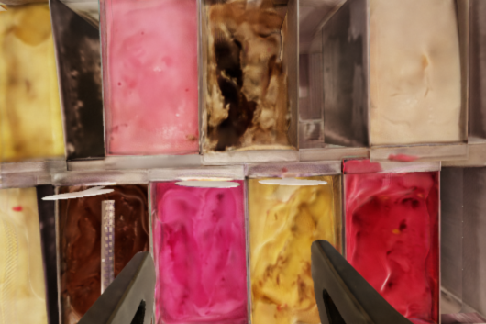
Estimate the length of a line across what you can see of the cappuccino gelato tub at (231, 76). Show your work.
Actual size ≈ 12.4 cm
Edge pixels: (200, 63), (298, 63)
Size in the image = 298 − 200 = 98 px
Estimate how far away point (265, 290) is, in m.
0.352
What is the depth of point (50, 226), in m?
0.351
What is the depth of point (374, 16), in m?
0.332
